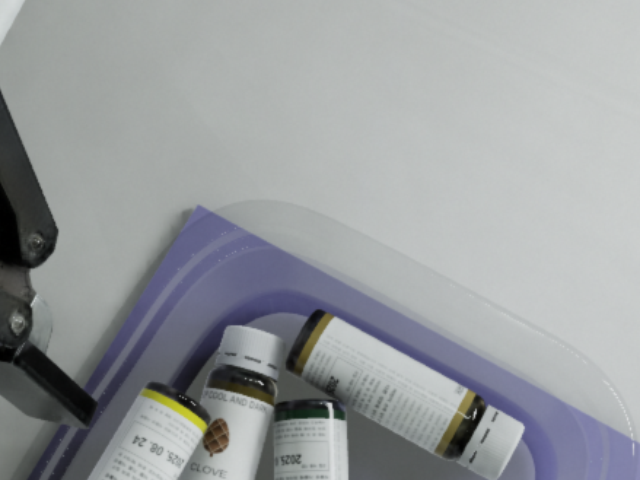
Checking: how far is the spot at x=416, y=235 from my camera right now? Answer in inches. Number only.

17.4

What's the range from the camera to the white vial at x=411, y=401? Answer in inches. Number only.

15.6

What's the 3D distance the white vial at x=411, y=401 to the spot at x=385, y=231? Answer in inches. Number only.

2.8

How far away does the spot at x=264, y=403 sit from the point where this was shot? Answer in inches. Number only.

15.8

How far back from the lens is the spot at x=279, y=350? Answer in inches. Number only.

16.1

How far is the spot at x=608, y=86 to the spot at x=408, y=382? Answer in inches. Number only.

5.4

